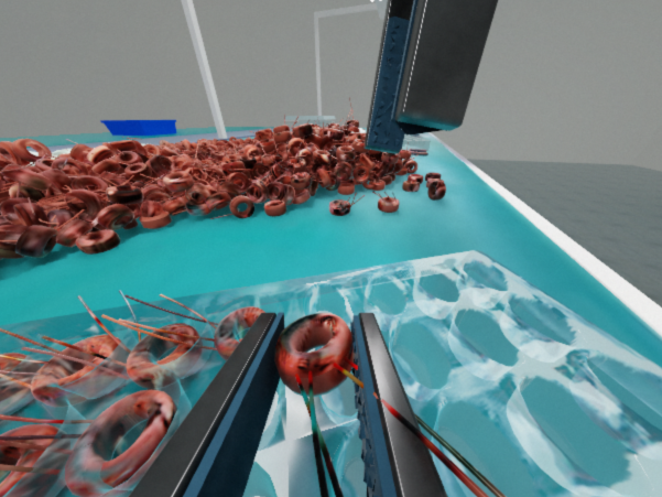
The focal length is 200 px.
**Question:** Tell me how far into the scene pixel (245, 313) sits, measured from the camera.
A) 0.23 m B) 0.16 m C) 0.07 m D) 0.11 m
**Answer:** D)

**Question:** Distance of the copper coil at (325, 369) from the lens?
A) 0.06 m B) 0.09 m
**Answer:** A)

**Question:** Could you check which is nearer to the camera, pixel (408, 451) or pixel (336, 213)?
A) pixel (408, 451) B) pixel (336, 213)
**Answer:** A)

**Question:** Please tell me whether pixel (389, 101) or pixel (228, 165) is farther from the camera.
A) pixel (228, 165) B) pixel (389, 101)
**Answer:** A)

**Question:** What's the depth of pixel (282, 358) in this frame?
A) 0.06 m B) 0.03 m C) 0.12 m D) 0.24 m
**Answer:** A)

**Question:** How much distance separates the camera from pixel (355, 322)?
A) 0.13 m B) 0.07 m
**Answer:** B)

